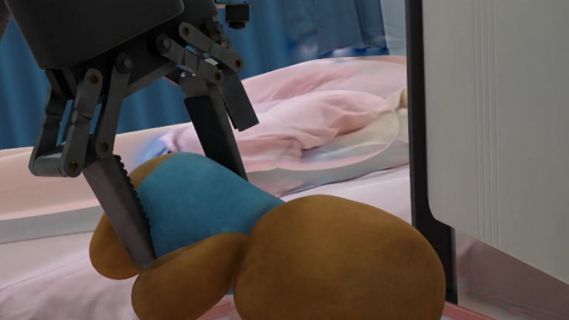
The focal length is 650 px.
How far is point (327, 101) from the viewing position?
1200mm

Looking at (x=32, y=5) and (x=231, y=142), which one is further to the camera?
(x=231, y=142)

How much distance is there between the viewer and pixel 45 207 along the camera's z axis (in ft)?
3.534

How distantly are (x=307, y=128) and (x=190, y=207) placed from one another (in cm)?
78.6

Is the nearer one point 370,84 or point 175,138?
point 175,138

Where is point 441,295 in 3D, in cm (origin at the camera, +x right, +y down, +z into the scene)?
(7.6, 6.6, 31.3)

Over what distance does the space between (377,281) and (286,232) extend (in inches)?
2.00

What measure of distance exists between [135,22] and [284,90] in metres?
1.090

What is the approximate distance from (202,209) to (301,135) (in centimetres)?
77.6

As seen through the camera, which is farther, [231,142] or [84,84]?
[231,142]

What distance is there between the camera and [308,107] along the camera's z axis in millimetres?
1186

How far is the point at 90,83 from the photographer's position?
311mm

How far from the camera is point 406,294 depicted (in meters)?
0.292

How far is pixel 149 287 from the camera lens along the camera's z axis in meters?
0.315

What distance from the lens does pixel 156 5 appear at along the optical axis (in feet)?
1.104

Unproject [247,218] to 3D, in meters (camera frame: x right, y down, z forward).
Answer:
(-0.019, 0.031, 0.341)

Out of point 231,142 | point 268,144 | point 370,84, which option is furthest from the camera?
point 370,84

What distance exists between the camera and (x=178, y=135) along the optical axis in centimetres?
113.1

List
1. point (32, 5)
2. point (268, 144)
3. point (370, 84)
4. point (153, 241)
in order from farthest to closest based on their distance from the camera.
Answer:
point (370, 84)
point (268, 144)
point (153, 241)
point (32, 5)

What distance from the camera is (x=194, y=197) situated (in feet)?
1.137

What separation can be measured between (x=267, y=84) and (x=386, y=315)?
3.892 ft

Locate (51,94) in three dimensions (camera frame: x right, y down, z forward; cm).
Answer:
(-11.7, -3.3, 32.5)

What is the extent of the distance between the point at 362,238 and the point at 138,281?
4.42 inches
